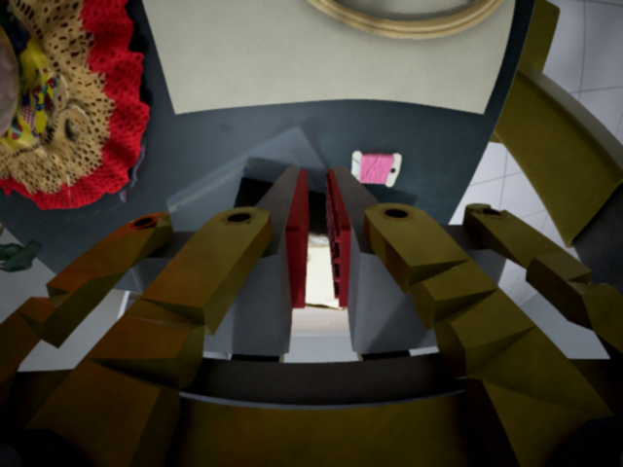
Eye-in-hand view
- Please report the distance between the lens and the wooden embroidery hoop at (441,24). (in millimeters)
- Close to 115 mm.
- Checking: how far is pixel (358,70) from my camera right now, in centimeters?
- Somewhere near 15.5 cm.
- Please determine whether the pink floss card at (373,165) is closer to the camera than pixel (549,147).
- yep
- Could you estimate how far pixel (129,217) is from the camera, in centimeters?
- 27.9 cm or so.
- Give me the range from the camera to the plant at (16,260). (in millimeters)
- 151 mm from the camera.
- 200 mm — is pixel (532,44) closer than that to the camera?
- nope
